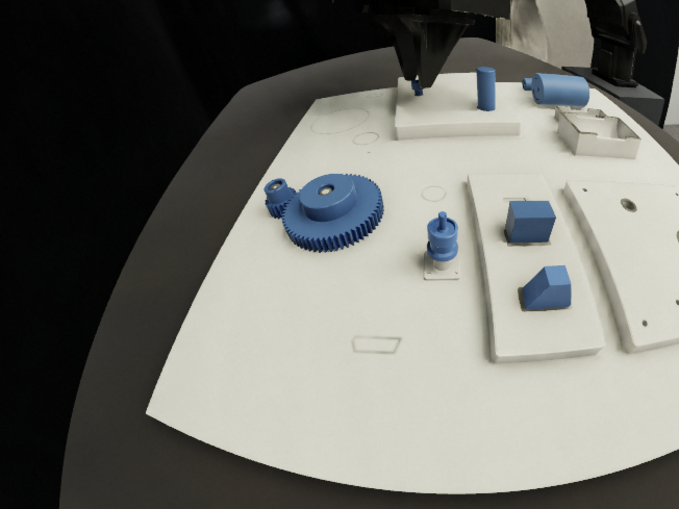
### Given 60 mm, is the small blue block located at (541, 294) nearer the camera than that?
nope

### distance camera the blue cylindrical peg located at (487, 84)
192 mm

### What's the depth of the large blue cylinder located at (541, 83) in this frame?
209 mm

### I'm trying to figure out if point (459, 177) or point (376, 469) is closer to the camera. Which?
point (376, 469)

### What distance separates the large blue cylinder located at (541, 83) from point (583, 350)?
258 mm

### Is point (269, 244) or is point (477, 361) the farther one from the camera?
point (269, 244)

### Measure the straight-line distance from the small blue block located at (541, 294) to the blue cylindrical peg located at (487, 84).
185 mm

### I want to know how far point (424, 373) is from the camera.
108 mm

